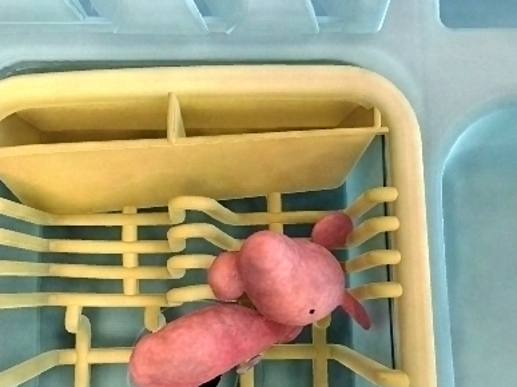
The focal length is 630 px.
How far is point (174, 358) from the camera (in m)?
0.170
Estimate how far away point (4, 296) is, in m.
0.170
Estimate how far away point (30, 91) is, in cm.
17.0
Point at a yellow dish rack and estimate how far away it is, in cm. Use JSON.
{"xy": [70, 175], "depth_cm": 18.3}
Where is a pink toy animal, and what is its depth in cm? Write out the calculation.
Pixel: (293, 290)
Edge pixels: (131, 354), (341, 268)
Apparent span = sqrt((341 - 131)**2 + (354 - 268)**2) = 227 px
Actual span ~ 6.3 cm
Distance from the camera = focal length * actual span / apparent span = 630 * 6.3 / 227 = 17.5 cm
